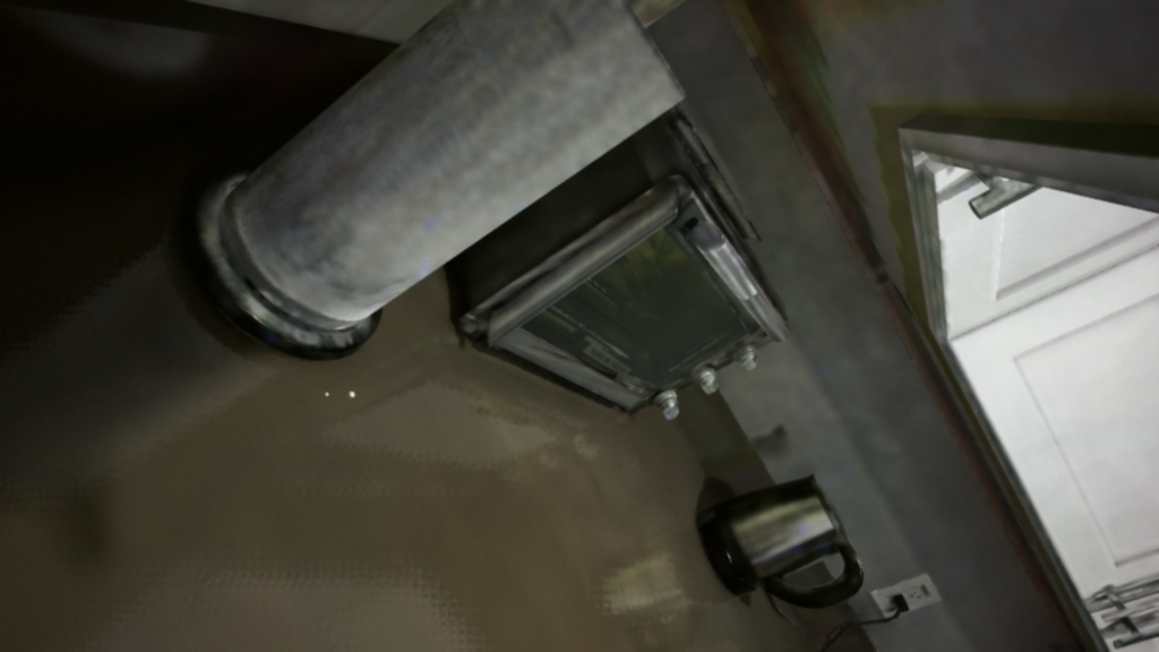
Input: How wide must the gripper open to fit around the silver electric kettle at pixel <770, 522> in m? Round it. Return JSON.
Output: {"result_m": 0.17}
Input: How far is the paper towel roll from where the picture was taken in m? Round it. Return JSON.
Output: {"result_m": 0.37}
Input: Work out how far the silver electric kettle at pixel <770, 522> is from the camera's viewpoint. In m, please. Round it. Return JSON.
Output: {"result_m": 0.98}
